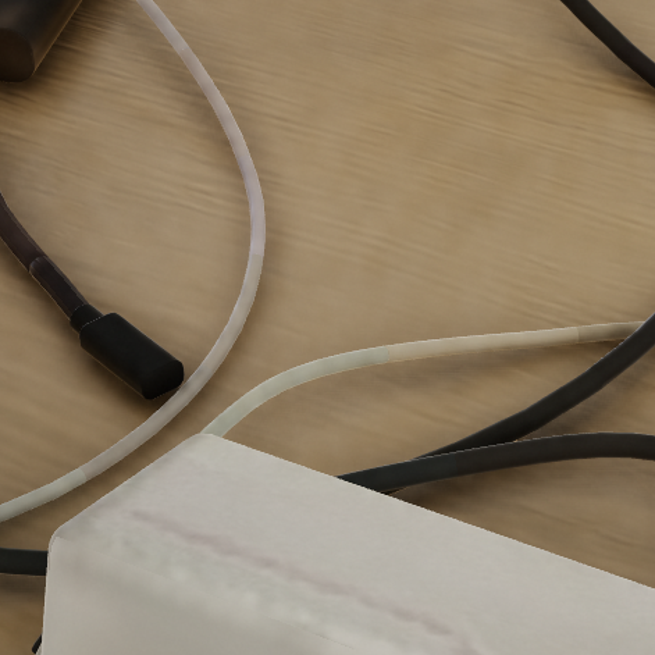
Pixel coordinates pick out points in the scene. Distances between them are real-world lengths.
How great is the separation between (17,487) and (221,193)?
124mm

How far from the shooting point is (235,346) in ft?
2.047

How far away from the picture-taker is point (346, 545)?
480 mm

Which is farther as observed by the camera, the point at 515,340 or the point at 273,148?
the point at 273,148

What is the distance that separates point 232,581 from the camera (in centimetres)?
46.4

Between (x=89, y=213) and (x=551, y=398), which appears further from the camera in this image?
(x=89, y=213)

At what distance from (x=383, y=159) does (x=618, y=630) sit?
9.88 inches

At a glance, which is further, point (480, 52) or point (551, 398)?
point (480, 52)

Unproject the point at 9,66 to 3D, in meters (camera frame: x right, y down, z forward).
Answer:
(-0.089, -0.073, 0.722)

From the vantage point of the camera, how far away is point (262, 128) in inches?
27.63

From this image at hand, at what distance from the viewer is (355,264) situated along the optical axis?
649mm

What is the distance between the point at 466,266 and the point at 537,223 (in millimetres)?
26

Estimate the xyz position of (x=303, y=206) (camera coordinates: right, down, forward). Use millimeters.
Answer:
(-6, -31, 671)

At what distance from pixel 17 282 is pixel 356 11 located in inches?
6.13

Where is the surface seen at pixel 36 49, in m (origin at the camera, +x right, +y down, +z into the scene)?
(-0.081, -0.078, 0.720)

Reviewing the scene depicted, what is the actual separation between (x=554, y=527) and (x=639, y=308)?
84 mm

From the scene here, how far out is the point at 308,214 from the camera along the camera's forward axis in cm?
66.8

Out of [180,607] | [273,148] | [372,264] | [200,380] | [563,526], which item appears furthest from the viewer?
[273,148]

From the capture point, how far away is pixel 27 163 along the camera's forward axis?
69.3 centimetres

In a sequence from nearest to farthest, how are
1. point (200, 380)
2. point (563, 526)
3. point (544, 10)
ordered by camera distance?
point (563, 526), point (200, 380), point (544, 10)

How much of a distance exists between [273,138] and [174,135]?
27mm

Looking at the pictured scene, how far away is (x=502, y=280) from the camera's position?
2.104ft

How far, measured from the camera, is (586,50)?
72.7 centimetres
